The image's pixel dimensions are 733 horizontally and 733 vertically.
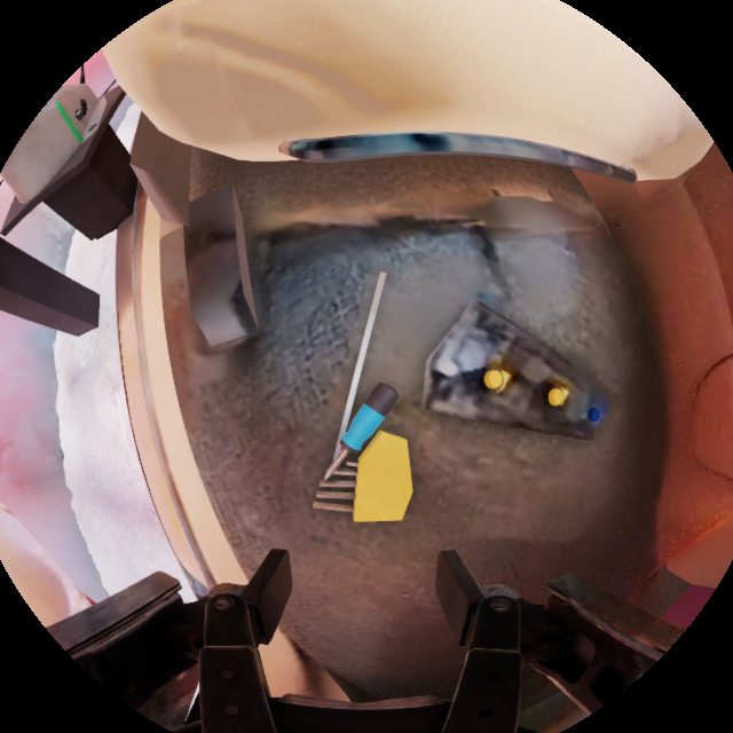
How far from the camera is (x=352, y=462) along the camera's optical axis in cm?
21.8

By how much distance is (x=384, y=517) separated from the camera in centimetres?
20.5

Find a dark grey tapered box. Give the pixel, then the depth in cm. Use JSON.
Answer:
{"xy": [536, 396], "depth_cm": 21.7}

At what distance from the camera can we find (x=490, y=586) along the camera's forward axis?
67mm

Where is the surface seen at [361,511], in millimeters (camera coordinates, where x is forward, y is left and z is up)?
(205, 4, -114)

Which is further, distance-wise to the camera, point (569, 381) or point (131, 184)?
point (131, 184)

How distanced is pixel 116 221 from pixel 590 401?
2.294ft

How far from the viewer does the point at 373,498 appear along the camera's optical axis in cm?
20.7

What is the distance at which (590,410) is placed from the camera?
0.697 feet

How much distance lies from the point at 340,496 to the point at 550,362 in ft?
0.71

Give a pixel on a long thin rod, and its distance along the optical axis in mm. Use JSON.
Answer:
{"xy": [376, 300], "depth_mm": 235}

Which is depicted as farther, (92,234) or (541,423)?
(92,234)

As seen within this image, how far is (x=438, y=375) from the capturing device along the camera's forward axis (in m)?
0.22

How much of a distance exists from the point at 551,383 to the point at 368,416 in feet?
0.54

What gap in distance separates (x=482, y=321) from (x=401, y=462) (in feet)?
0.43

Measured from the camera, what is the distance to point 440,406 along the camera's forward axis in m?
0.22

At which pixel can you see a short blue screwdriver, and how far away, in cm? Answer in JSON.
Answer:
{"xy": [357, 430], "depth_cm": 20.9}

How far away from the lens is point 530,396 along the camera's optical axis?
0.711ft

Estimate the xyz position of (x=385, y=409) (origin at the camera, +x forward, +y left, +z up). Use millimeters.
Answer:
(211, -14, -32)

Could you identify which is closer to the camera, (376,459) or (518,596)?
(518,596)
